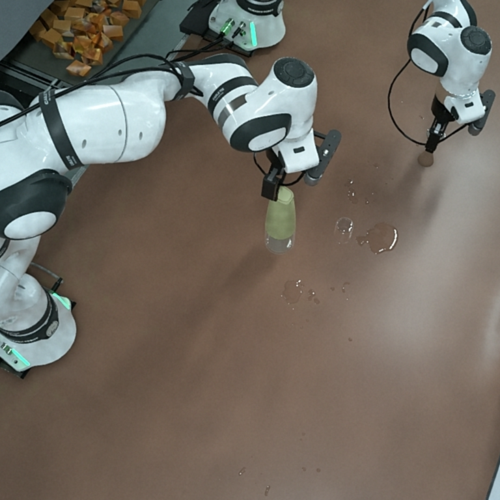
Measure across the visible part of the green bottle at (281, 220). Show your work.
Actual size ≈ 6.9 cm
Endpoints: (265, 220), (295, 220)
Size in pixels = 295 - 265 = 30 px
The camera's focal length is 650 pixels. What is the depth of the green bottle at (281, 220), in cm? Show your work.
Distance = focal length · actual size / size in pixels = 650 · 6.9 / 30 = 149.5 cm
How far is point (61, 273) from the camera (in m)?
1.545
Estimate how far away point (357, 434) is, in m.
1.414
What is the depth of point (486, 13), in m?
2.019
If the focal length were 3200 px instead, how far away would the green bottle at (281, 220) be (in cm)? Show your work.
Distance = focal length · actual size / size in pixels = 3200 · 6.9 / 30 = 736.0 cm
